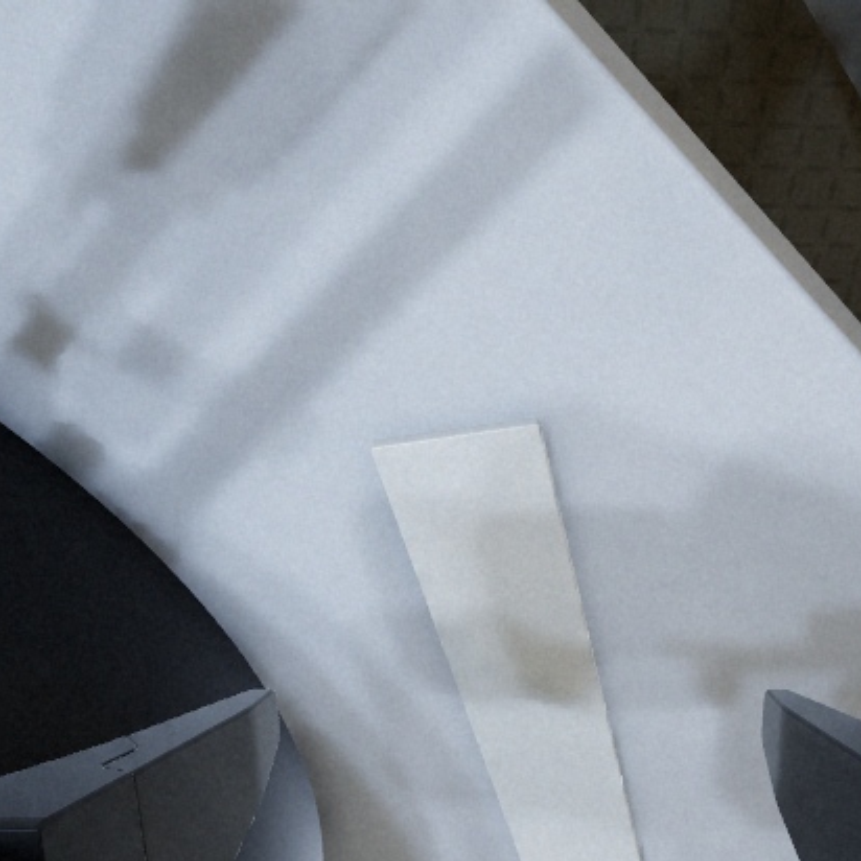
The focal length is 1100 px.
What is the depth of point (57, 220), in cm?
21.0
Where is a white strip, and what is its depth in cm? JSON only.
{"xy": [498, 531], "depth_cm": 26.2}
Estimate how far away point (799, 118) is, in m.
0.98
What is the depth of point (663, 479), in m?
0.26
